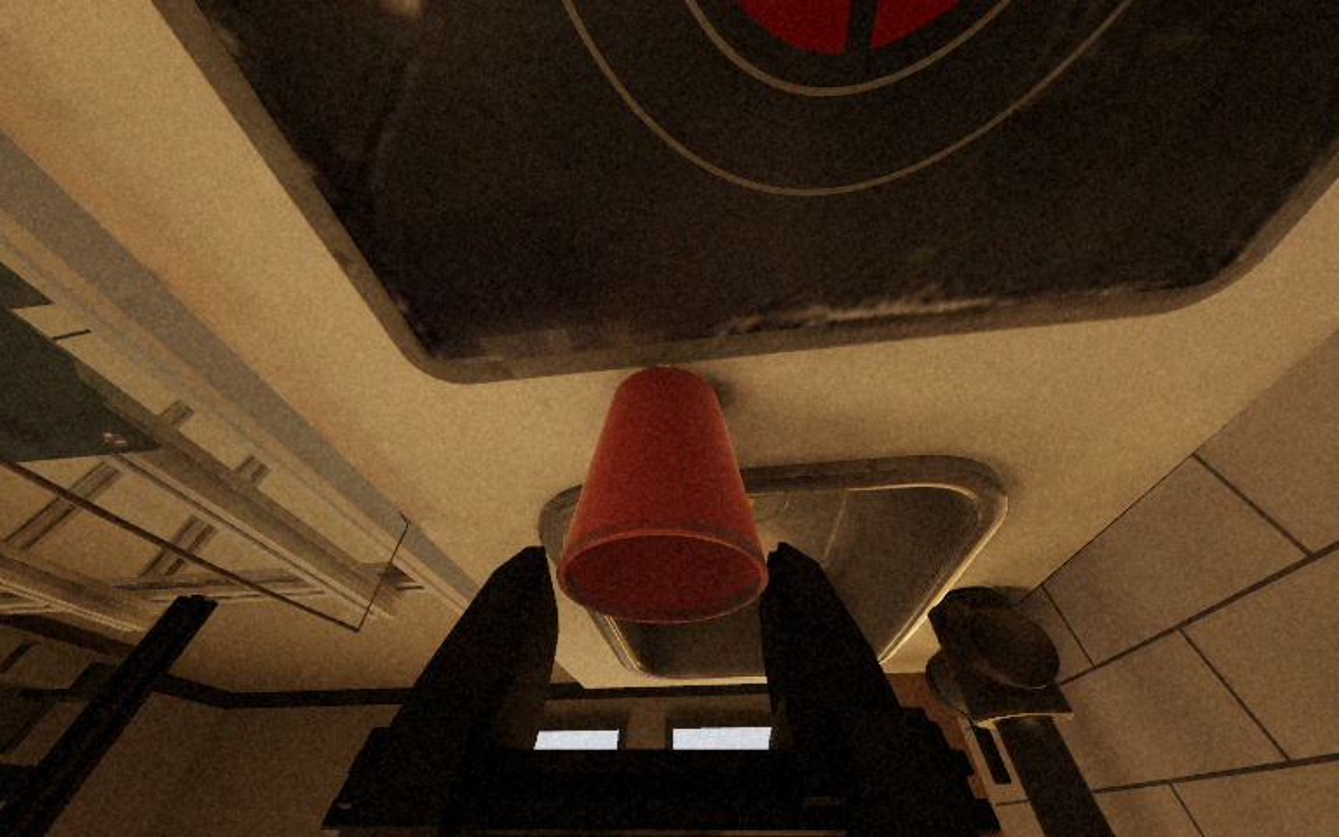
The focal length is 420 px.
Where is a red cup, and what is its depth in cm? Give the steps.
Location: (638, 539)
Opposite edges: (646, 622), (718, 399)
Size in the image = √((718 - 646)² + (622 - 399)²) = 234 px
Actual size ≈ 5.7 cm
Distance from the camera = focal length × actual size / size in the image = 420 × 5.7 / 234 = 10.2 cm
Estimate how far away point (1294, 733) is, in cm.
11.8
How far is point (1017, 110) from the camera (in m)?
0.069
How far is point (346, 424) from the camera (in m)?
0.128
